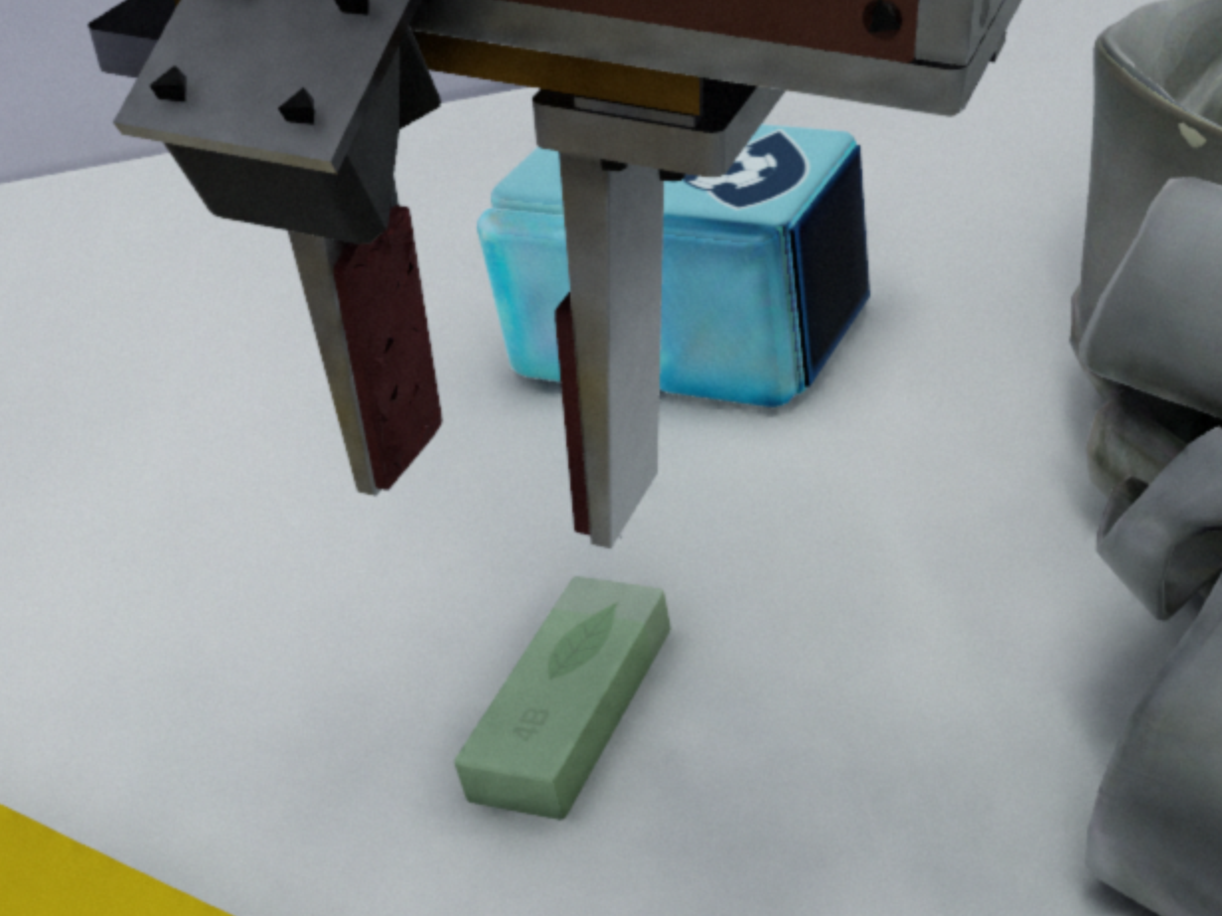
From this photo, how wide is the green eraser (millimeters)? About 23 mm, judging by the image.
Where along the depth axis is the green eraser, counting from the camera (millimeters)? About 312 mm.
